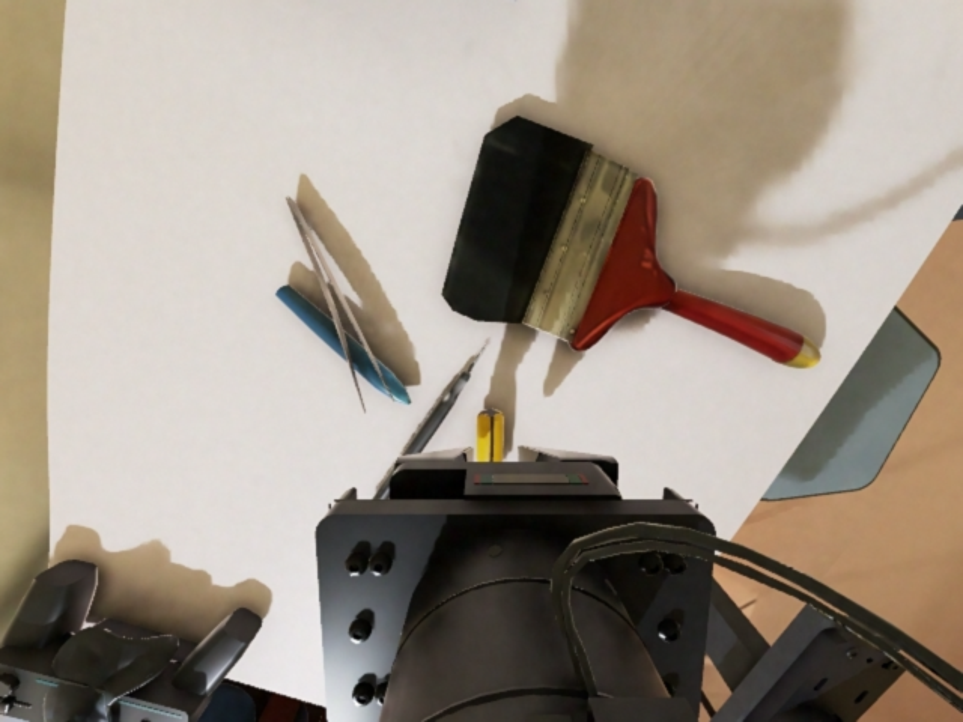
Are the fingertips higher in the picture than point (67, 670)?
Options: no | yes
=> yes
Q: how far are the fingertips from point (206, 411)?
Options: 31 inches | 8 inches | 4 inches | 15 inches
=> 8 inches
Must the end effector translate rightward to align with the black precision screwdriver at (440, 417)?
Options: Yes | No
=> No
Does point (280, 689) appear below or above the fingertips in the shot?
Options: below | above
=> below
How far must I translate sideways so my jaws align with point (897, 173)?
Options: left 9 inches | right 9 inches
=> right 9 inches
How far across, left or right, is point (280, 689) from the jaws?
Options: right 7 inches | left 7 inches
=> left 7 inches
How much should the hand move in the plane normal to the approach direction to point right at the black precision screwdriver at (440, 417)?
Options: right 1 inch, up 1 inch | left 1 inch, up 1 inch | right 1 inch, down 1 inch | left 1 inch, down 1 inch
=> left 1 inch, up 1 inch
